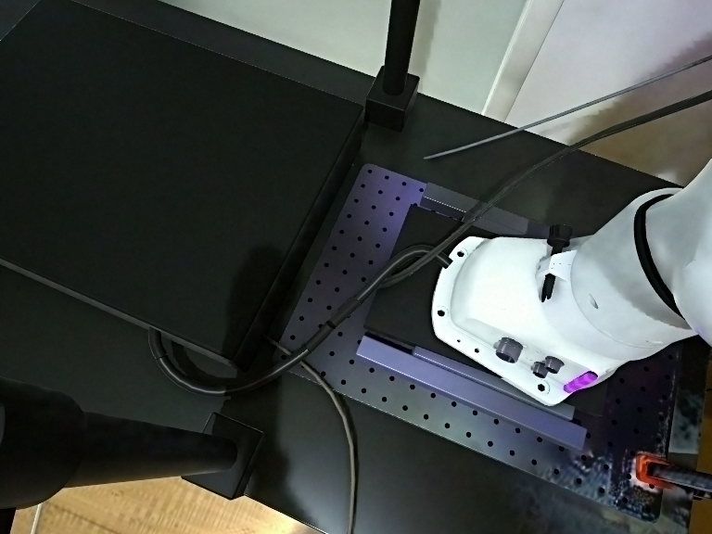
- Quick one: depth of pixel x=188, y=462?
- around 32.6 cm
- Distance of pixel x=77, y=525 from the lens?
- around 117.7 cm
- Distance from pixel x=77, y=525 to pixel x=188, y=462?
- around 115.6 cm
